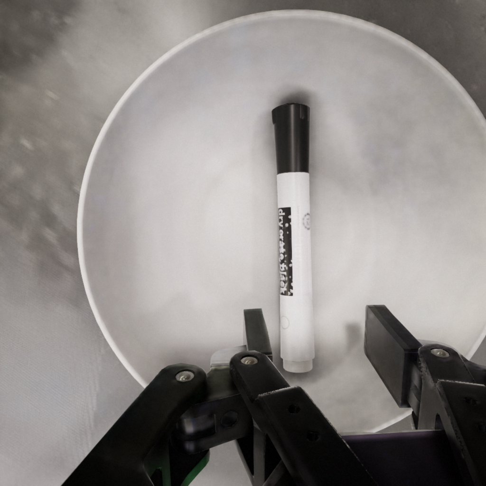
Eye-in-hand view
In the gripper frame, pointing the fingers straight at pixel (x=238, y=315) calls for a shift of 1.1 in to the left and 0.7 in down.
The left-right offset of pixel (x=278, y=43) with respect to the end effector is 0.5 in to the left.
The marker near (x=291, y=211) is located 2.2 in from the end effector's fingertips.
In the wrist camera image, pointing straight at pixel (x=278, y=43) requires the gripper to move up.
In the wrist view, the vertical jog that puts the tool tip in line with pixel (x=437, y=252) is 0.8 in up.
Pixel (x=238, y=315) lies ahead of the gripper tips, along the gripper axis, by 2.0 in.
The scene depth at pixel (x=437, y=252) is 7.9 in.
